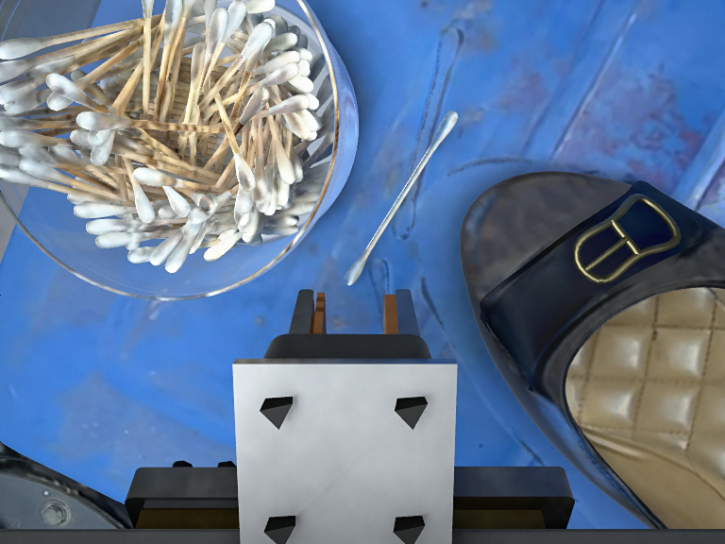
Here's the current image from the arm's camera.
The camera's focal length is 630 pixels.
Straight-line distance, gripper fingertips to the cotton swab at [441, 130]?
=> ~77 mm
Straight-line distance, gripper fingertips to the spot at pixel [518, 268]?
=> ~54 mm
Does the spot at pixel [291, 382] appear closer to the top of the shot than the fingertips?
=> no
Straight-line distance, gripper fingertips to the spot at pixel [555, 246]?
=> ~64 mm
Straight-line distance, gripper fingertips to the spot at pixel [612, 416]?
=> ~114 mm
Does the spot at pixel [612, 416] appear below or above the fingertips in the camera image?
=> below
